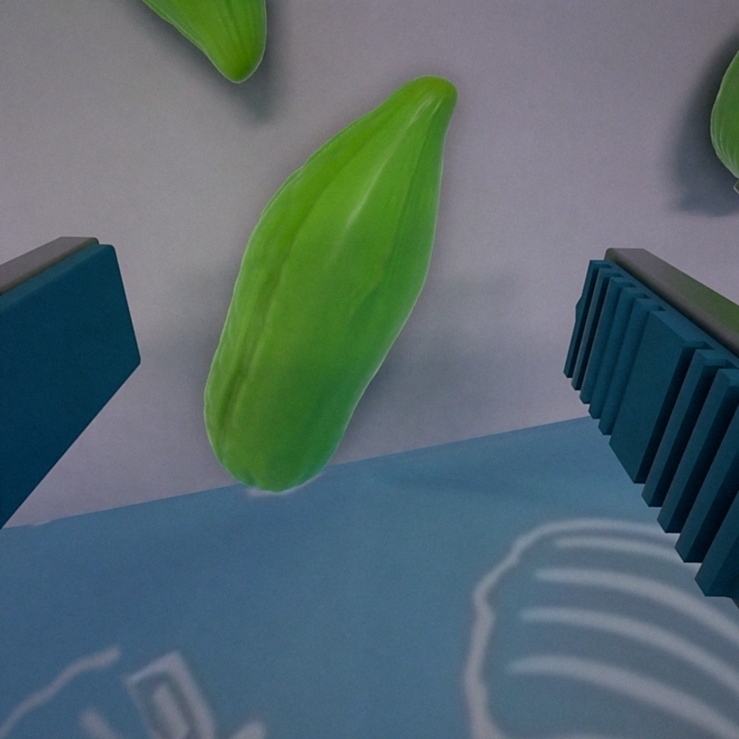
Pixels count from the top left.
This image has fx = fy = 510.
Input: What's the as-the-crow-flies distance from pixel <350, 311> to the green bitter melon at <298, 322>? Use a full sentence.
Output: The straight-line distance between pixel <350, 311> and the green bitter melon at <298, 322> is 1.3 centimeters.
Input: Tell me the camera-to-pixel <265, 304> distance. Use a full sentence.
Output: The estimated depth of pixel <265, 304> from the camera is 12.9 centimeters.
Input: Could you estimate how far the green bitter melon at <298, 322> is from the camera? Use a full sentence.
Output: The camera is separated from the green bitter melon at <298, 322> by 12.6 centimeters.
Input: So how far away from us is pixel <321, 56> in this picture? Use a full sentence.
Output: The distance from the camera to pixel <321, 56> is 14.1 centimeters.
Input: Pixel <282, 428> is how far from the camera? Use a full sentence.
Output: Pixel <282, 428> appears at a camera distance of 14.4 centimeters.
